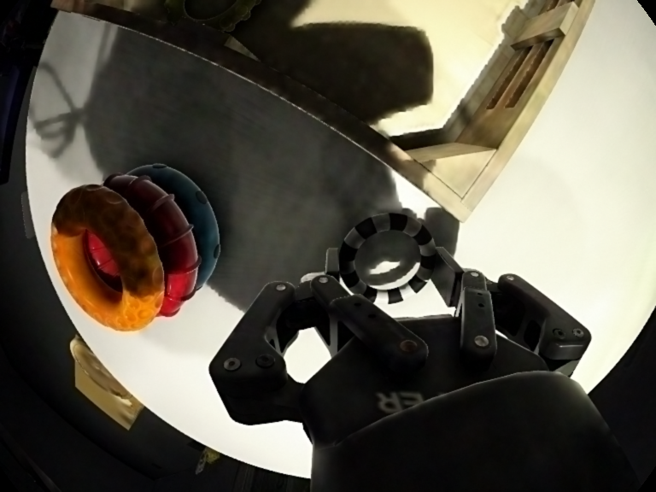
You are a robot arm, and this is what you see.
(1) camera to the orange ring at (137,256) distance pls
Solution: 10 cm.
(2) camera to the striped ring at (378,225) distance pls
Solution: 15 cm.
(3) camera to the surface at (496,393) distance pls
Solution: 3 cm.
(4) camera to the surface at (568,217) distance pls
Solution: 16 cm.
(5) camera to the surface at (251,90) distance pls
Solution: 14 cm.
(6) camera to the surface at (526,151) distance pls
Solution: 15 cm.
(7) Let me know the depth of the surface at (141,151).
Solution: 16 cm.
